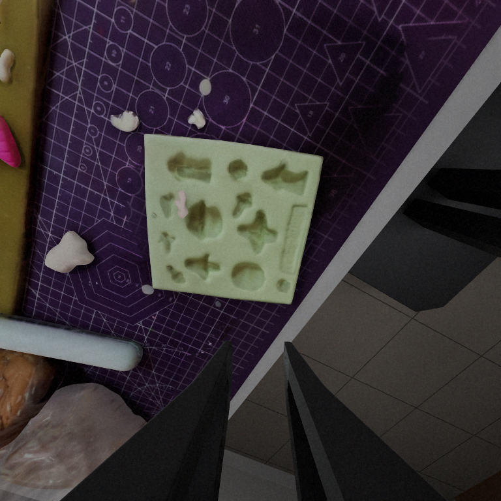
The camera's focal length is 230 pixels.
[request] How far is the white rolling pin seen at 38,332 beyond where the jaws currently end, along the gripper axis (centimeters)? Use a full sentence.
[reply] Depth-wise, along the approach, the white rolling pin seen at 38,332 lies in front of the fingers by 7.0 cm.
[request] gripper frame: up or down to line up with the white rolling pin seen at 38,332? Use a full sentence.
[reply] To aim directly at the white rolling pin seen at 38,332, the end effector must shift, in its own frame, down.
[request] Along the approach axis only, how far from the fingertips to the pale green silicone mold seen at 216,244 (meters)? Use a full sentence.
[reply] The fingertips would draw even with the pale green silicone mold seen at 216,244 after a forward move of 0.073 m.
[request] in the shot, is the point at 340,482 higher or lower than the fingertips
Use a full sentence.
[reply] In the shot, the point at 340,482 appears lower than the fingertips.
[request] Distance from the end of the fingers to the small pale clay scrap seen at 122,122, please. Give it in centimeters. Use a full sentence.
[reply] The small pale clay scrap seen at 122,122 is located 16.0 cm from the end effector's fingertips.
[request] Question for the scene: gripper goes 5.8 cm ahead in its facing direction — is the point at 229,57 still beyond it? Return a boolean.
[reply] True
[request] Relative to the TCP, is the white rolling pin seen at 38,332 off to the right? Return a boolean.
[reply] False
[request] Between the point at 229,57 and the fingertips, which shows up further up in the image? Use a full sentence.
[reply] The point at 229,57 is further up in the image.
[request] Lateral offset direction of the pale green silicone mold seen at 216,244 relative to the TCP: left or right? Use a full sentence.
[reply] The side of the gripper that the pale green silicone mold seen at 216,244 is on is the left.
